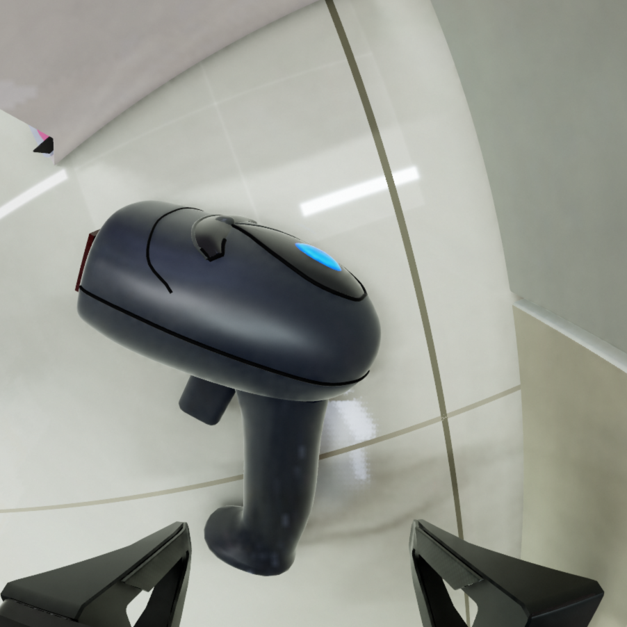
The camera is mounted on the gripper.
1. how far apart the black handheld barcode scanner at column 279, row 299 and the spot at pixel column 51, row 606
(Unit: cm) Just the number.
9.2
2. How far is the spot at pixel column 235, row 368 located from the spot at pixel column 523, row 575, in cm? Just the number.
9.2
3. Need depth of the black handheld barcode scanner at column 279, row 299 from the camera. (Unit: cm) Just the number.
10.7
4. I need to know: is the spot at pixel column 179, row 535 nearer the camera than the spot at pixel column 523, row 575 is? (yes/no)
no
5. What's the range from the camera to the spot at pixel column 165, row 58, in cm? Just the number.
11.8
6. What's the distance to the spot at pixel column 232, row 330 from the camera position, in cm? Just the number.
10.3
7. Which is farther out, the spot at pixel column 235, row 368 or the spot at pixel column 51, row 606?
spot at pixel column 235, row 368
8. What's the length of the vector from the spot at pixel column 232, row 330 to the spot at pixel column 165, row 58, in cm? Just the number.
9.9
